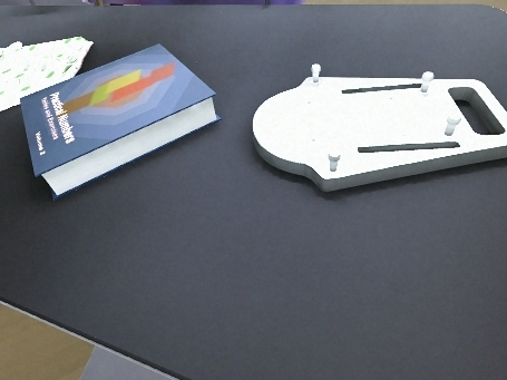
**What is the maximum extent of the white plate at pixel (396,142)?**
Approx. 28.3 centimeters

**I need to know which of the blue book and the white plate at pixel (396,142) is farther from the camera.**
The blue book

**Any idea how far the blue book at pixel (98,123) is from the white plate at pixel (396,142)?**
Approx. 35.5 centimeters

